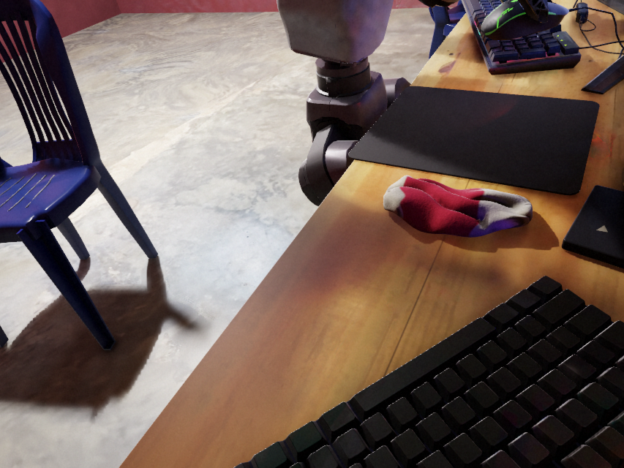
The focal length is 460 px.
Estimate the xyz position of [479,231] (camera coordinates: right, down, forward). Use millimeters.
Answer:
(154, -2, 415)

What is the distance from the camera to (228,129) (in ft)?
8.04

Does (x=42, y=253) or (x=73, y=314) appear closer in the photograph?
(x=42, y=253)

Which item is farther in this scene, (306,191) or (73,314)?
(73,314)

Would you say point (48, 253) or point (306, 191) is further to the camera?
point (48, 253)

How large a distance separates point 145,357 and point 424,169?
1115mm

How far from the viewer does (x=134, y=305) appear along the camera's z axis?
1524 millimetres

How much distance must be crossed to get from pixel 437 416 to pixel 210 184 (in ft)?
6.11

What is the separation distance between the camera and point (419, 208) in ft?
1.45

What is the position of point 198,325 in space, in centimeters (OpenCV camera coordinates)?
(-34.3, 27.6, 141.0)

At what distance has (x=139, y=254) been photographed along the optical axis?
5.678 feet

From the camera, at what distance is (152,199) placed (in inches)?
79.91

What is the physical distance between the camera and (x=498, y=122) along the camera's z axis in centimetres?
57.3

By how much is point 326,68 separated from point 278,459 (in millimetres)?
585

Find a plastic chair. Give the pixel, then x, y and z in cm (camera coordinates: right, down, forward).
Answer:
(45, 183), at (-75.5, -14.3, 134.2)

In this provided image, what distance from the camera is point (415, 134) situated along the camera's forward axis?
1.910ft

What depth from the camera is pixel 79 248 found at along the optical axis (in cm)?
173.0

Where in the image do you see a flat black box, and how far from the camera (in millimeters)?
(622,221), 395 millimeters

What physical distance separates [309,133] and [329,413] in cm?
205.4
